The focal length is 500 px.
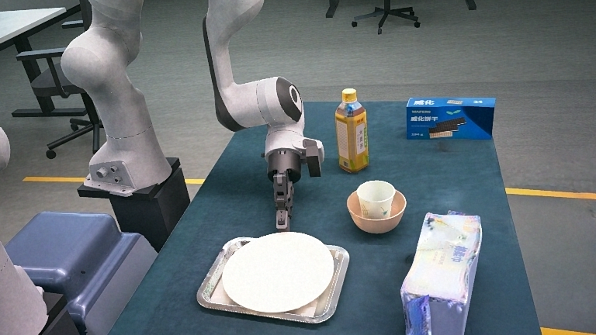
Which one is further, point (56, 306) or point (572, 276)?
point (572, 276)

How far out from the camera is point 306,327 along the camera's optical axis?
0.839m

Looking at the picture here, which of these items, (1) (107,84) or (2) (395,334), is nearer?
(2) (395,334)

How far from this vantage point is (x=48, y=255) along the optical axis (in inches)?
40.53

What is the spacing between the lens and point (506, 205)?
1058 millimetres

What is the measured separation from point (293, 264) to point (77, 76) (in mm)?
580

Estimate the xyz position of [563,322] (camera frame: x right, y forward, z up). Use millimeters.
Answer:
(890, 1681, -523)

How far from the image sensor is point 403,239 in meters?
1.003

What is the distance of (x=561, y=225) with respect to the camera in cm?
209.4

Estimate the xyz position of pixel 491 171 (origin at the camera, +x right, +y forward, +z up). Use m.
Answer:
(0.453, 1.171, -0.010)

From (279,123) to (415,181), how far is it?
0.347 metres

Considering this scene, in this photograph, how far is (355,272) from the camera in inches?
36.90

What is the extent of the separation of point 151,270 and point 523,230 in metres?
1.646

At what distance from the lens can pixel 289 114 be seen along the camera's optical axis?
1070 mm

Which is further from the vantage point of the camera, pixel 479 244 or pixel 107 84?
pixel 107 84

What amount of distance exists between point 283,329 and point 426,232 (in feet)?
0.965

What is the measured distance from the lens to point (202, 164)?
2841mm
